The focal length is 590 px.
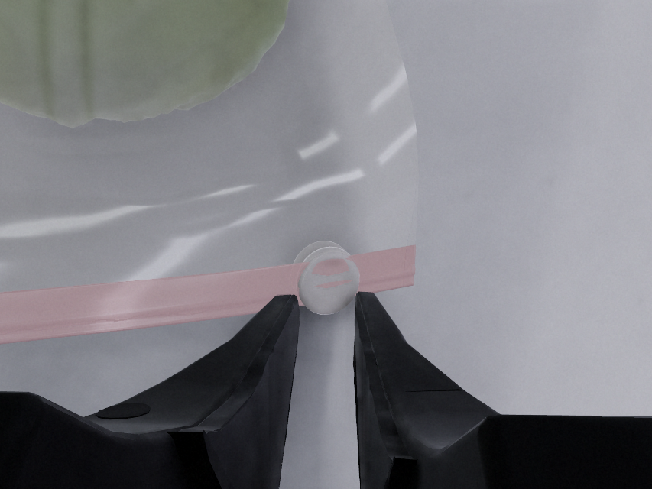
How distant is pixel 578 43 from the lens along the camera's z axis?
0.631 feet

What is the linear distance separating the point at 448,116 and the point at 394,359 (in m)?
0.11

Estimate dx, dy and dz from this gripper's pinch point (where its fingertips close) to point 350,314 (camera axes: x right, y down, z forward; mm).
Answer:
(8, 12, 40)

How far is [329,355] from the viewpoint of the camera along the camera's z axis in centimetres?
18.3

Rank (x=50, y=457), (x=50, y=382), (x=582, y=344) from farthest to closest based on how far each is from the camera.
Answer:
1. (x=582, y=344)
2. (x=50, y=382)
3. (x=50, y=457)

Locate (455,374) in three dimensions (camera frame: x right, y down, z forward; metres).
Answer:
(0.042, 0.042, 0.195)

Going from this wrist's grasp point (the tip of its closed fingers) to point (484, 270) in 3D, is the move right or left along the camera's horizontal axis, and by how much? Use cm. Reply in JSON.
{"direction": "right", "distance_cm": 5.2}

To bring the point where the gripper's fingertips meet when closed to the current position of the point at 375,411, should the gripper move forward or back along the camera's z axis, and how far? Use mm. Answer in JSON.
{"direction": "back", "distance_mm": 64}

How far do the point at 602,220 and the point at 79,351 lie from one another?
0.562ft

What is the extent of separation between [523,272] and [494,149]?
0.138 feet

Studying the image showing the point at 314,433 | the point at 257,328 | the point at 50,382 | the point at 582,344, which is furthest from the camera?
the point at 582,344

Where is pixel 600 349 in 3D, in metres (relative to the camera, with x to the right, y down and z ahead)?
(0.096, 0.037, 0.208)

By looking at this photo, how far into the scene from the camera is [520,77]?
188 mm

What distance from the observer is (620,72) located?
0.648 ft

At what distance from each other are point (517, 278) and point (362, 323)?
0.09 meters

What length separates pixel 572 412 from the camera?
20.8cm

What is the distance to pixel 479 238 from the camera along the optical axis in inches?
7.53

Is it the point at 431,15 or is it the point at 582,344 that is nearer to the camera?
the point at 431,15

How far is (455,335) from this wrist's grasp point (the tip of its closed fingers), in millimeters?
68

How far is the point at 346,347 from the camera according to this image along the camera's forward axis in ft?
0.60

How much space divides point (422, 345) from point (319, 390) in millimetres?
36

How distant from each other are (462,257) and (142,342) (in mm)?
101

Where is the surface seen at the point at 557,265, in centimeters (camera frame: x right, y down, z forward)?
(7.8, 0.7, 20.0)

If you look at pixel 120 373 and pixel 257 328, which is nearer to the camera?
pixel 257 328

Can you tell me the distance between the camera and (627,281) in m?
0.21

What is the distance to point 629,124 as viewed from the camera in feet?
0.66

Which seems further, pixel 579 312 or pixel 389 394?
pixel 579 312
